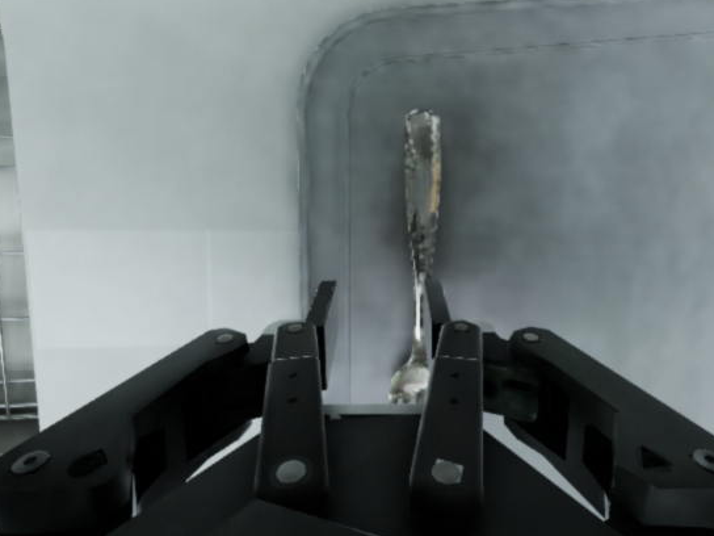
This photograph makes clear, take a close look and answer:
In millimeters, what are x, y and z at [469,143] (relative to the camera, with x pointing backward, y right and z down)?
(-200, 52, -58)

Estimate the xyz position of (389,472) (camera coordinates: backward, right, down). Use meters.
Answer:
(-0.092, 0.006, 0.035)

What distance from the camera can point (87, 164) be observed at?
0.199 m

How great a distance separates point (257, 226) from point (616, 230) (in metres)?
0.171

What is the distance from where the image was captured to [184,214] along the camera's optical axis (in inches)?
8.20

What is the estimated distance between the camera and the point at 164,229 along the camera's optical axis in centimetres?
21.0

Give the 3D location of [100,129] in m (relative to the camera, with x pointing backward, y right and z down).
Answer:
(-0.194, -0.106, -0.061)

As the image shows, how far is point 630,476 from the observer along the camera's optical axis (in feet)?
0.279

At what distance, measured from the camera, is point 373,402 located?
24.3cm

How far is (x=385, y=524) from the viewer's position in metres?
0.082

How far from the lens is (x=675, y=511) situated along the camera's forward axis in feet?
0.272

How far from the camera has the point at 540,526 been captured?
0.081 metres

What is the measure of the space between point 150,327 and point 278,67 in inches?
5.13

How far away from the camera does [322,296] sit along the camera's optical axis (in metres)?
0.165

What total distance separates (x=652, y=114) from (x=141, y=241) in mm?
241

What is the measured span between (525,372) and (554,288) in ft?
0.383
